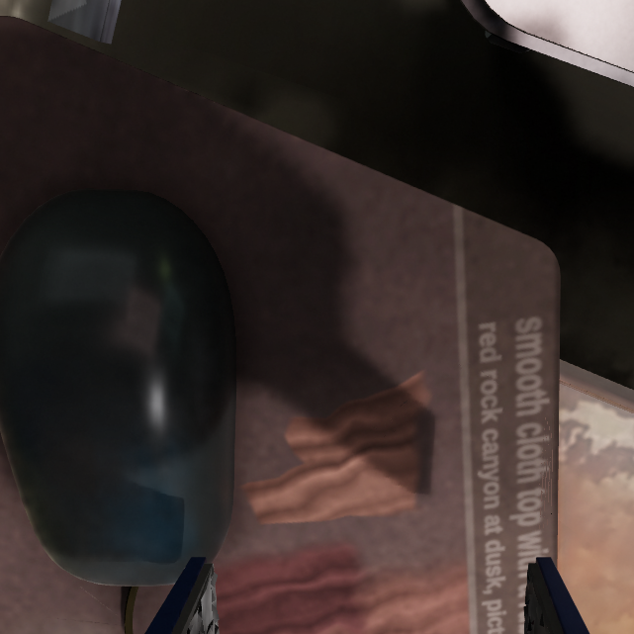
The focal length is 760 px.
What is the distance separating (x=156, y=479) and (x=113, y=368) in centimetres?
3.1

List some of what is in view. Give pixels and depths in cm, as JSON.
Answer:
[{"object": "black computer mouse", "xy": [153, 325], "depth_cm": 18.4}]

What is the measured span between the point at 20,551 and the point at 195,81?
0.781 meters

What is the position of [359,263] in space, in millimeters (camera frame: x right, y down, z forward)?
(12, -14, 207)

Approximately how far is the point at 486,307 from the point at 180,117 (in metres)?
0.093

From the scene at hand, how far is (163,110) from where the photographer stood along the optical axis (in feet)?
0.654

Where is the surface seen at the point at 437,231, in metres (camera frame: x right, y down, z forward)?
(0.032, -0.022, 0.203)

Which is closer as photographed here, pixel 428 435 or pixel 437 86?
pixel 428 435

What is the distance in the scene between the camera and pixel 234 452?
22.4cm

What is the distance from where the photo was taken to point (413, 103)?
36.50 inches

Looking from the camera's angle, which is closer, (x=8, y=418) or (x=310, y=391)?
(x=8, y=418)

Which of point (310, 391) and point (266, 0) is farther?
point (266, 0)

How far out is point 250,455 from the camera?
224mm

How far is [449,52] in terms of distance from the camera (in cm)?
91.0

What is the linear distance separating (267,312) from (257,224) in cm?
2.4

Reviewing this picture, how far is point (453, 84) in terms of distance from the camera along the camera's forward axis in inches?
36.17

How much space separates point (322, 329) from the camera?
0.213 m

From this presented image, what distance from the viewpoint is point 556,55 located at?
2.129 ft
